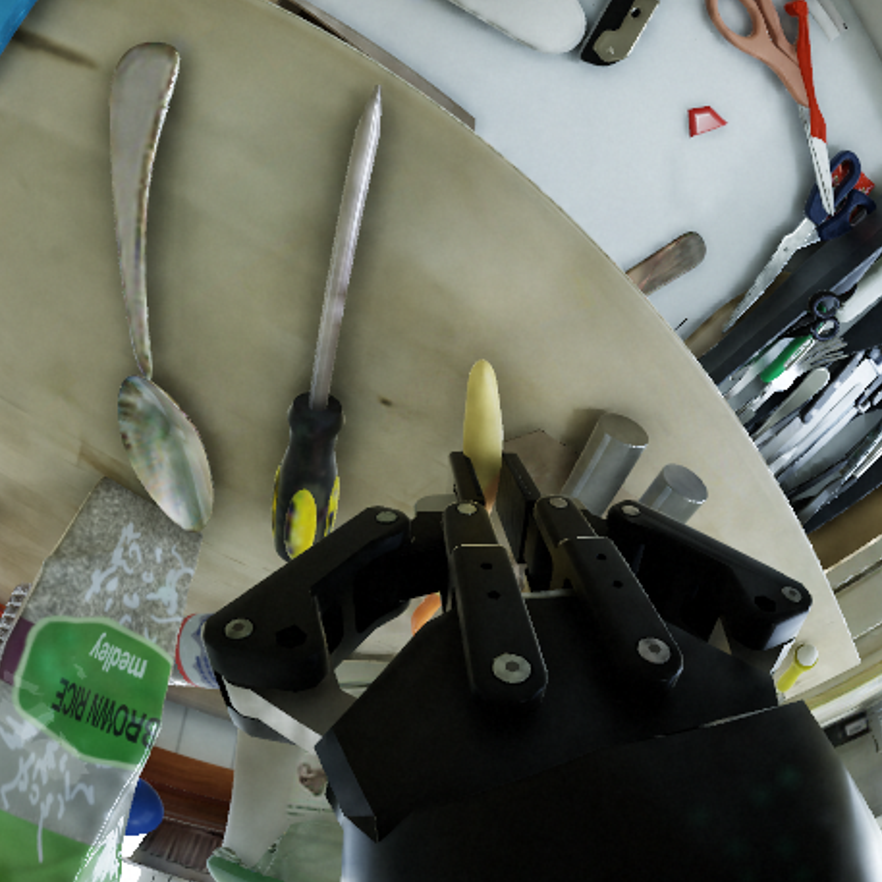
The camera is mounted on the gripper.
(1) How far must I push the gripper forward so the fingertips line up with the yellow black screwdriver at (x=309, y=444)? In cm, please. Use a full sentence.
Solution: Looking down the gripper's axis, the fingertips are behind the yellow black screwdriver at (x=309, y=444) by 1.1 cm.
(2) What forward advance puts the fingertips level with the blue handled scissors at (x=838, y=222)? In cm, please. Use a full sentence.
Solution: The forward offset of the blue handled scissors at (x=838, y=222) from the gripper's fingertips along the gripper's axis is 14.4 cm.
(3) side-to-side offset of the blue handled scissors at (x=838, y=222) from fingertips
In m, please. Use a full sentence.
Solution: The side-to-side move that centers the gripper on the blue handled scissors at (x=838, y=222) is 0.321 m to the right.
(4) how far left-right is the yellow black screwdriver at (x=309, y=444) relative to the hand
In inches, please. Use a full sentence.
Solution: The lateral shift required before the jaws line up with the yellow black screwdriver at (x=309, y=444) is 2.4 in to the left.
